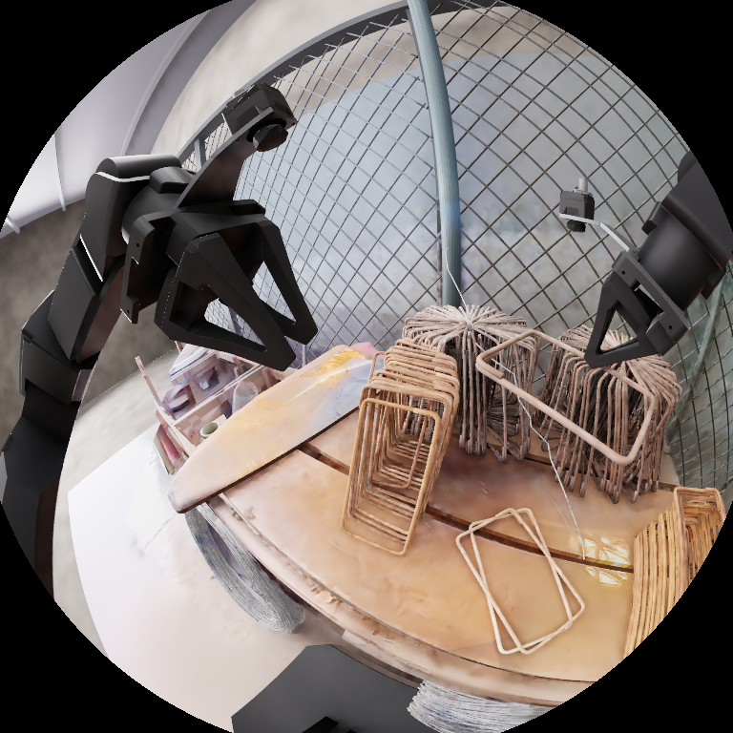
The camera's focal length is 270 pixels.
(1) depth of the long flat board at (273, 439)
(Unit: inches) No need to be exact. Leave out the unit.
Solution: 19
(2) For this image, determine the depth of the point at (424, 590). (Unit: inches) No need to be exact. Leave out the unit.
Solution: 10
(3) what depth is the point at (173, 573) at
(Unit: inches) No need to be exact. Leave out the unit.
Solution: 37
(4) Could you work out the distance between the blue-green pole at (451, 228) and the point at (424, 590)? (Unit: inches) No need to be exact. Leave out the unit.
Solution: 26
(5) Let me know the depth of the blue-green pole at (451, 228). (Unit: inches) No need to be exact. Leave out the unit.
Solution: 21
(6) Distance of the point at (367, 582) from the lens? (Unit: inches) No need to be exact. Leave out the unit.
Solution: 10
